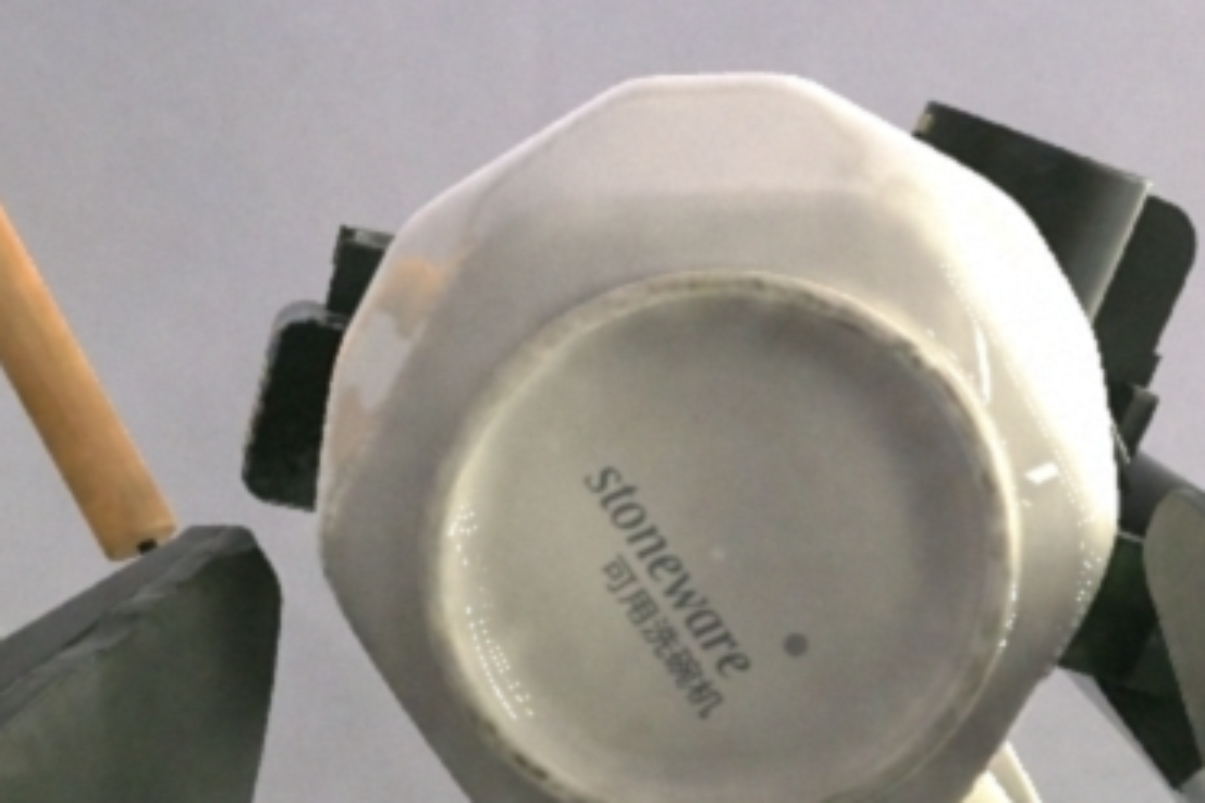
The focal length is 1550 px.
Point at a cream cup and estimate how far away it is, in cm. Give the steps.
Location: (716, 380)
Opposite edges: (323, 437), (1112, 538)
Span in the image = sqrt((1112 - 323)^2 + (538 - 437)^2) = 795 px
True span ≈ 6.7 cm
Distance = focal length * true span / span in the image = 1550 * 6.7 / 795 = 13.1 cm
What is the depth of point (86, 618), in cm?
11.4
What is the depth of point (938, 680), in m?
0.127
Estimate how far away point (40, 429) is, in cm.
38.6
